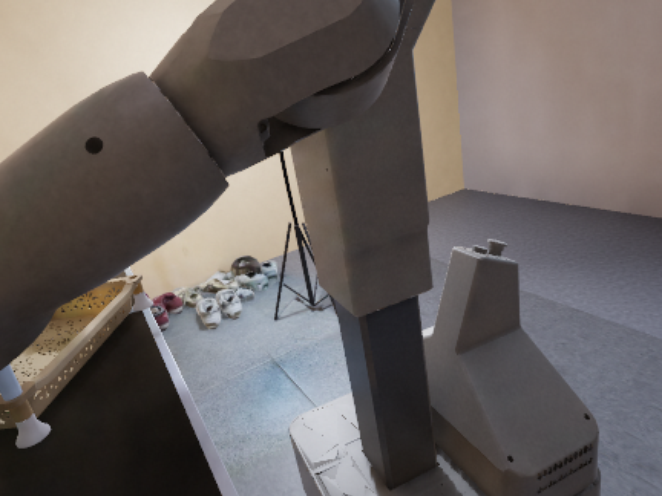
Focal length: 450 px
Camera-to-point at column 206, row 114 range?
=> about 27.1cm
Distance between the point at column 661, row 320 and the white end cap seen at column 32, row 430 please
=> about 193.3cm
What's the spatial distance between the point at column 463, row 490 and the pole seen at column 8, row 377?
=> about 80.5cm
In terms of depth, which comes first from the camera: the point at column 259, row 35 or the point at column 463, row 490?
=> the point at column 259, row 35
